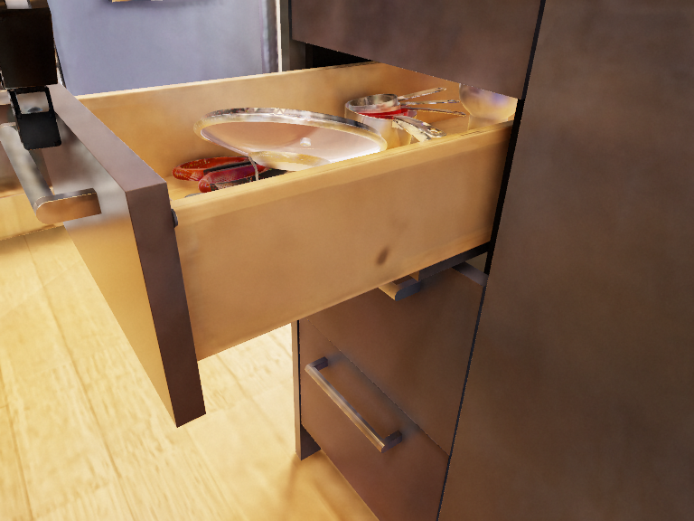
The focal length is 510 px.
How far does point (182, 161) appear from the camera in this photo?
1.727 feet

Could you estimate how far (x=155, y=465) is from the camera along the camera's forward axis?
3.060 feet

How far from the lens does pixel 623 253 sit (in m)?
0.33

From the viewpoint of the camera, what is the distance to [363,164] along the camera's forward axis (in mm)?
333

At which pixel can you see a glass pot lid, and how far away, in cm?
(265, 133), 40.4 cm

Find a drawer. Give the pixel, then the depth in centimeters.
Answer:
(395, 454), 65.5 centimeters

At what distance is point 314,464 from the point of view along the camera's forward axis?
3.096 ft

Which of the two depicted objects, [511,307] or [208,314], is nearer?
[208,314]

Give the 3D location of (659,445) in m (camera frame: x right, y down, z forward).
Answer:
(0.212, 0.126, 0.350)

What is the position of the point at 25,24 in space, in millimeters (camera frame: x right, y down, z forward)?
(-159, -117, 255)

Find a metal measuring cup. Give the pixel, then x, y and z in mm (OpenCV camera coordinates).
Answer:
(423, 127), at (77, -135, 520)

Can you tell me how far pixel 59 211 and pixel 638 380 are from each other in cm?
37.6

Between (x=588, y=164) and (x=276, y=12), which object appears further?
(x=276, y=12)

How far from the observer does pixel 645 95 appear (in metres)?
0.29

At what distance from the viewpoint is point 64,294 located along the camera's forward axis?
137.4 centimetres

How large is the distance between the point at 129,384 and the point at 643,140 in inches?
42.38

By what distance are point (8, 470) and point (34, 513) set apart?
11.7 centimetres

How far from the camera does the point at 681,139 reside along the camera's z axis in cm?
28.5

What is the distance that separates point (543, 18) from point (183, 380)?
31.4 cm

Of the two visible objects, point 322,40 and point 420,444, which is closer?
point 322,40
